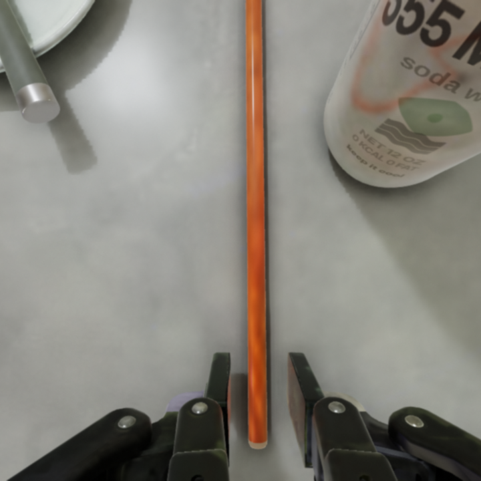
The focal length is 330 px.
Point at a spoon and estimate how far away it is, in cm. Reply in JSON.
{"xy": [20, 77], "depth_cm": 14.0}
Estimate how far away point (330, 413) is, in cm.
8.8
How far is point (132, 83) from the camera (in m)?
0.169
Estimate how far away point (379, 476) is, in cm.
6.2
